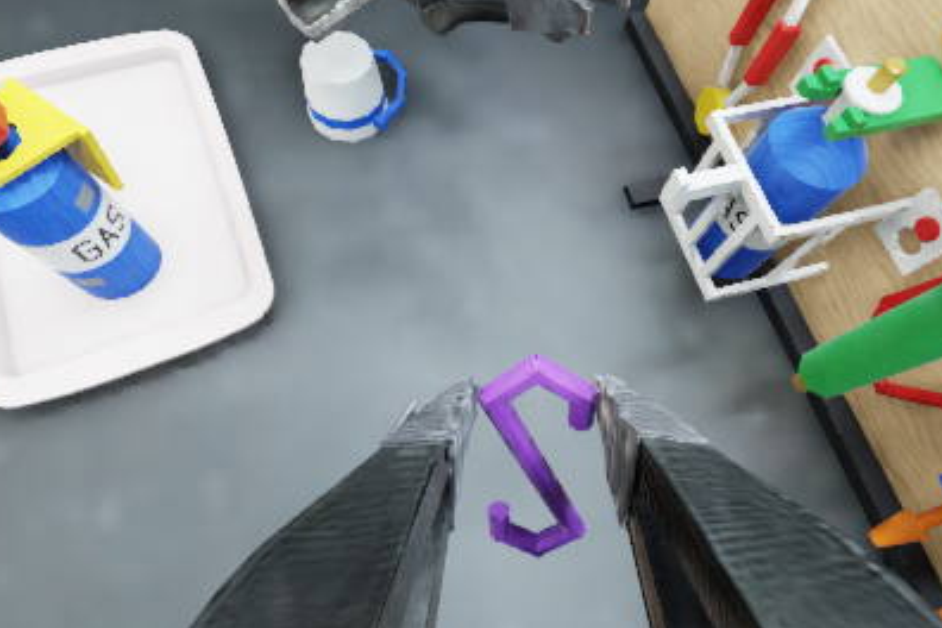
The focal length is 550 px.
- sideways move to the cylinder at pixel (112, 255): 7.9 inches left
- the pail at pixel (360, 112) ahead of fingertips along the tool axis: 10.2 inches
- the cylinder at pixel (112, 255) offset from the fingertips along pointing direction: 5.8 inches
